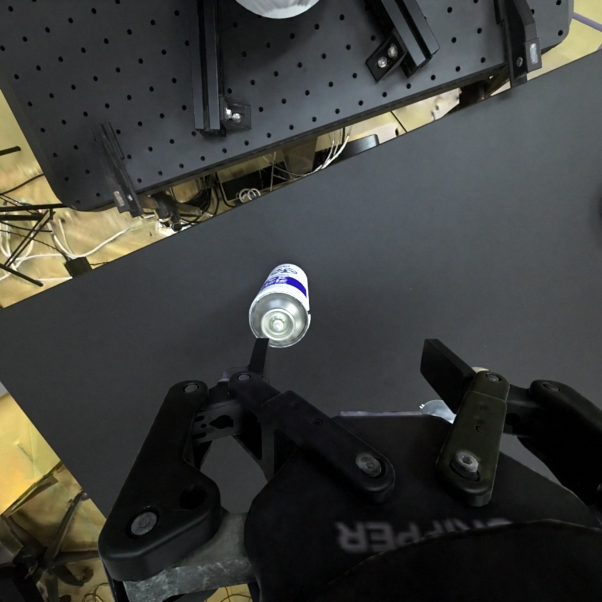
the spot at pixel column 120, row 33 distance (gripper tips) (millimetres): 442
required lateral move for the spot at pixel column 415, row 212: right
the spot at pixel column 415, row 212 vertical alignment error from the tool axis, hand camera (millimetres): up by 73
